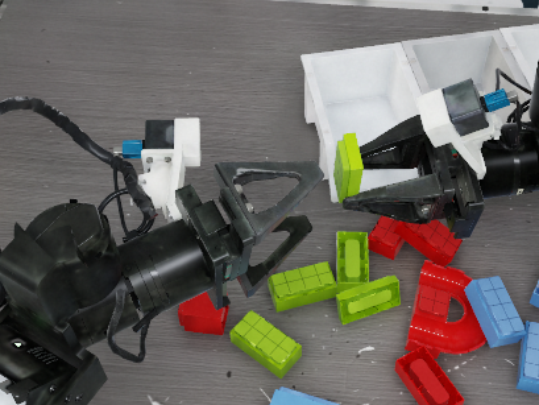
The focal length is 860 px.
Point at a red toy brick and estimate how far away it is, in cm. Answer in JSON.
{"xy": [431, 391], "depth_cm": 78.3}
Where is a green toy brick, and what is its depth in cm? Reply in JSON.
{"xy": [356, 265], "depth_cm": 87.3}
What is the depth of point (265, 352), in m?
0.807
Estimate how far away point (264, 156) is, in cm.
100.0
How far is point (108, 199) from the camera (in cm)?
64.4
